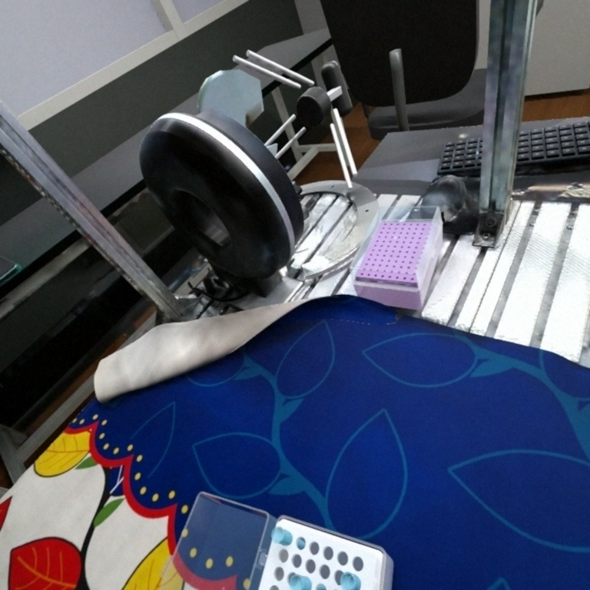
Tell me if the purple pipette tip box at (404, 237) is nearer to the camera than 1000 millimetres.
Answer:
yes
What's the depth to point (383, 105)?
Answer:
1274 millimetres
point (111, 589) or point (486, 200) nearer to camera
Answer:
point (111, 589)
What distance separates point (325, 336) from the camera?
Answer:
434 millimetres
